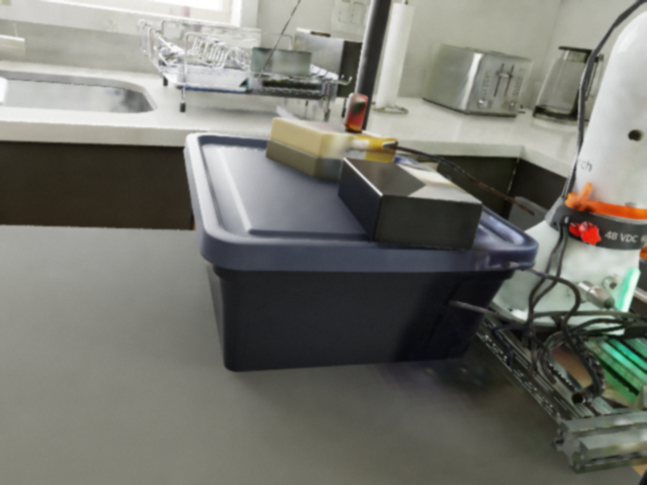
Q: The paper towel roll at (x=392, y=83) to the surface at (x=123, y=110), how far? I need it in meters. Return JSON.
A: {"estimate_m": 0.76}
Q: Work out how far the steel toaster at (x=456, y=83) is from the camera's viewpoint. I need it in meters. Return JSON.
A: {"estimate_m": 1.76}
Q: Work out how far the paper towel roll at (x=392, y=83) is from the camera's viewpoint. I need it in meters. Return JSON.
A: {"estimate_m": 1.55}
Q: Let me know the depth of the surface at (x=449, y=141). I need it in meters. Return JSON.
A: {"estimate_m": 1.32}
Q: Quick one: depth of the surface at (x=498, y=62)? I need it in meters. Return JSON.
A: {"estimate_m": 1.70}
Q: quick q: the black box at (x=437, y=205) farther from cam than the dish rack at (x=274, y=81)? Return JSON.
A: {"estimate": false}
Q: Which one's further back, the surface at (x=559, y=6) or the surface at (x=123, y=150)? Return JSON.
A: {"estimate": "surface at (x=559, y=6)"}
